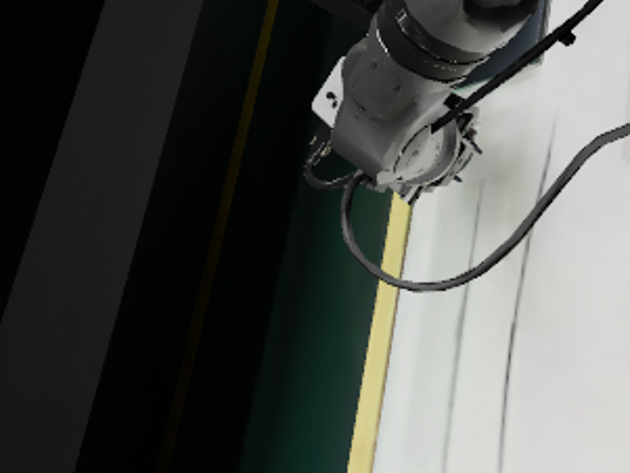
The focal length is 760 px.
Query: Less than 29 centimeters from the camera: is that where the spot at pixel 47,53 is? Yes or no?
Result: no
Query: Is it the case that the spot at pixel 423,289 is closer to the camera than the spot at pixel 176,342? Yes or no?
Result: yes
Query: Distance from the spot at pixel 423,289 to the spot at pixel 47,53? Use a full sentence.
Result: The distance of the spot at pixel 47,53 from the spot at pixel 423,289 is about 36.6 centimeters.
